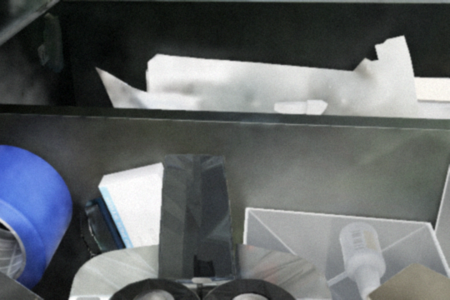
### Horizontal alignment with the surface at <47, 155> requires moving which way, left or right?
left

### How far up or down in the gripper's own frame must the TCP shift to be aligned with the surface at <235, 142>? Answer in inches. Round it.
down 5 inches

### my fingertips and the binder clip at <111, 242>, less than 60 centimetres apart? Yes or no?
yes

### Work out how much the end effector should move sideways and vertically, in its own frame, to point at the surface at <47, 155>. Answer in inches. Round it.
left 5 inches, down 6 inches

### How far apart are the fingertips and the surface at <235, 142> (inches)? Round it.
13 inches

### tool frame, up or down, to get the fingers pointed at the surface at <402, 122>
down

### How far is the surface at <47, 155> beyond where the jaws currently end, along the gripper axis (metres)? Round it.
0.33 metres

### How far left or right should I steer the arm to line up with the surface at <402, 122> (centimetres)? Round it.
right 17 centimetres

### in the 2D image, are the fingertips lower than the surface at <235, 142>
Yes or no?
yes

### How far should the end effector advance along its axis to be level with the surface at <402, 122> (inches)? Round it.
12 inches

